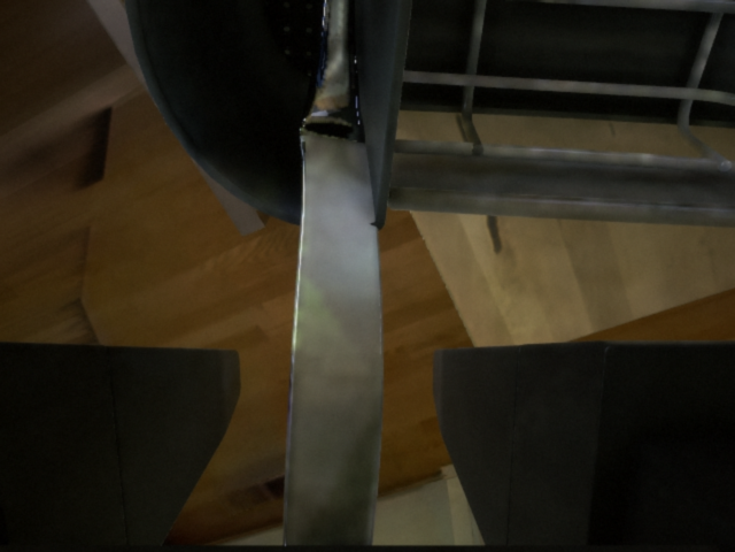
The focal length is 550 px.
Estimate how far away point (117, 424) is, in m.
0.074
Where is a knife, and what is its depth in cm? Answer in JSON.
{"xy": [331, 206], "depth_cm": 13.1}
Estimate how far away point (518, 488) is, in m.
0.073
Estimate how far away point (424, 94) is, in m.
0.224
